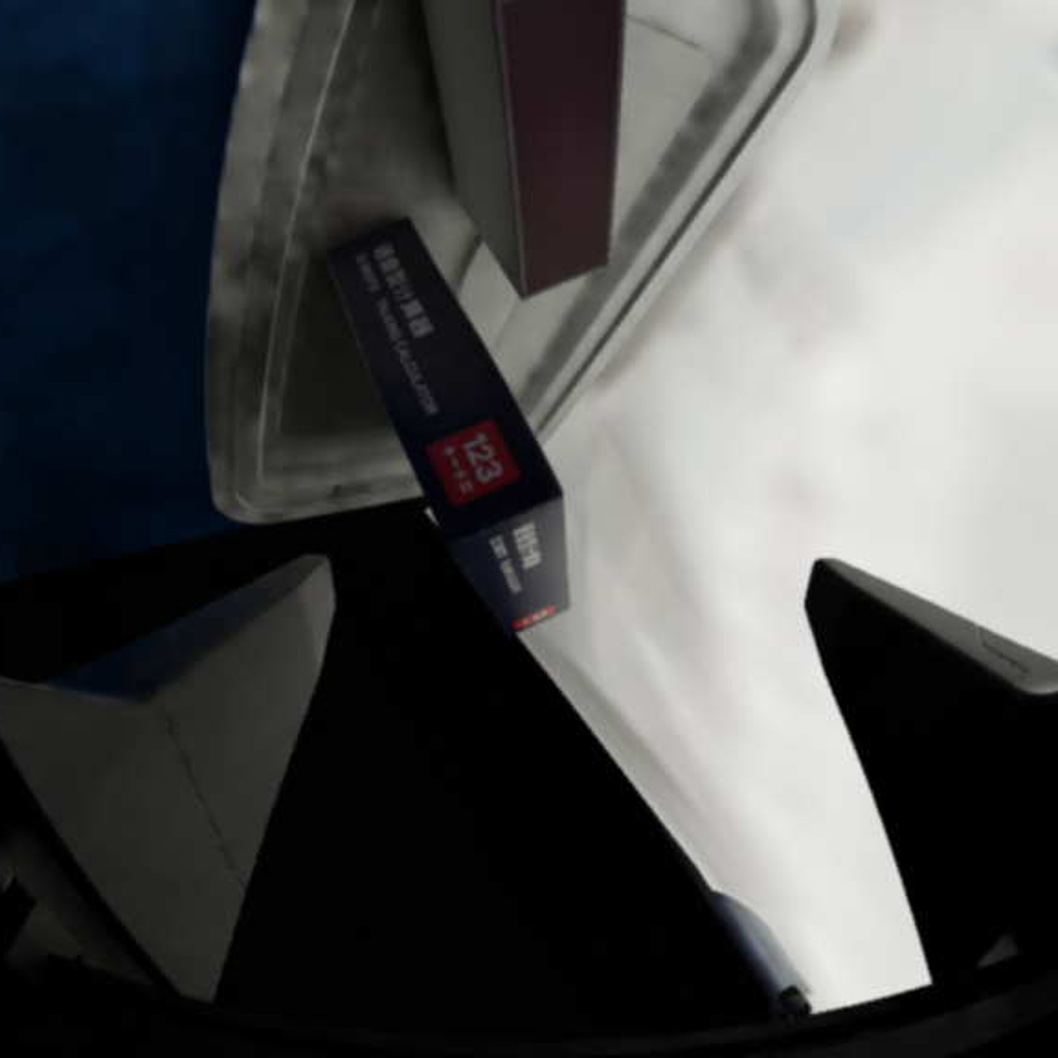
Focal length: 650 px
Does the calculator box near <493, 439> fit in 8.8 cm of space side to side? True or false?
true
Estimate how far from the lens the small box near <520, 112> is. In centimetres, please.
About 14.8 cm.
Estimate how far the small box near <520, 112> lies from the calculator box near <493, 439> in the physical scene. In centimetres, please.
Close to 9.9 cm.
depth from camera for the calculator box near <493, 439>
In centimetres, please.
20.1 cm, roughly.
